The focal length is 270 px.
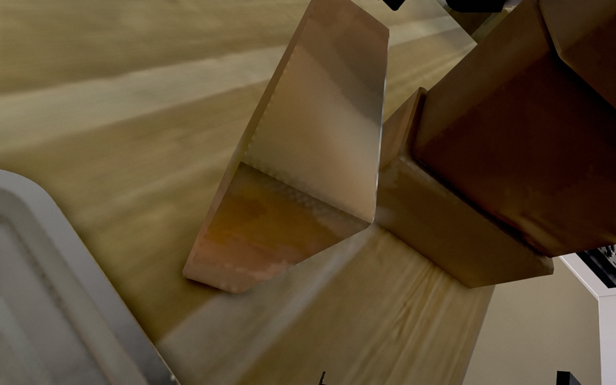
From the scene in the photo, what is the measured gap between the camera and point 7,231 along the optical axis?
0.148 m

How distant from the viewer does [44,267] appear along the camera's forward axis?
5.72 inches

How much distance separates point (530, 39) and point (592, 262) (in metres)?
0.474

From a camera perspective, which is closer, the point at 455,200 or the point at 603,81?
the point at 603,81

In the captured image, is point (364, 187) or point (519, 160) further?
point (519, 160)

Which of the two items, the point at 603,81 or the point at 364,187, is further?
the point at 603,81

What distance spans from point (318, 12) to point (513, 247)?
0.803ft

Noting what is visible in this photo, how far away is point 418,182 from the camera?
224 millimetres

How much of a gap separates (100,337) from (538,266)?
32.5 cm

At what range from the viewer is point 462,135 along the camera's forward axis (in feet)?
0.617

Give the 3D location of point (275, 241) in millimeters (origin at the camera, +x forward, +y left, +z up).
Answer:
(99, 12, -18)

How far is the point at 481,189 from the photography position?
0.213 metres

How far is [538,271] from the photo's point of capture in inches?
9.43

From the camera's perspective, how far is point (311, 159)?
73mm

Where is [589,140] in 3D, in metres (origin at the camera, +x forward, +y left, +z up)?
(0.160, -0.168, 0.031)

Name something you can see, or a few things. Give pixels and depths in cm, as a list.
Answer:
- orange box [299,193]: 6.8 cm

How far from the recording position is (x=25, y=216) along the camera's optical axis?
145 millimetres

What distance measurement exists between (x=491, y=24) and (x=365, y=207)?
1008 mm
